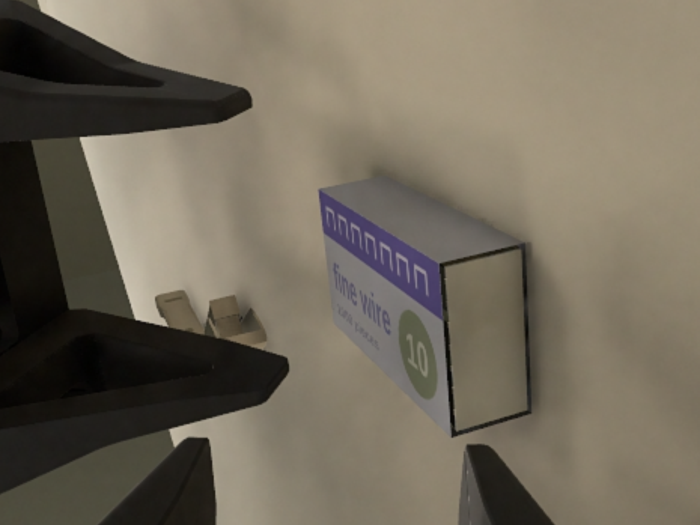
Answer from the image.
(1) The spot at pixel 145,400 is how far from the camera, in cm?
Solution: Close to 17.1 centimetres.
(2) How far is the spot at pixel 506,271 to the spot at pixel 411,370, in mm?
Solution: Best guess: 25 millimetres.
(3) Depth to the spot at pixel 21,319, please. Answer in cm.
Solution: Close to 21.3 centimetres.
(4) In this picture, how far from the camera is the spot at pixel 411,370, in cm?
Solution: Roughly 14.4 centimetres.
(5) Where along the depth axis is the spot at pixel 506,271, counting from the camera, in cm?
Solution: Somewhere near 13.0 centimetres.
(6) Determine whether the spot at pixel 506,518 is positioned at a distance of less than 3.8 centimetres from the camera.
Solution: no
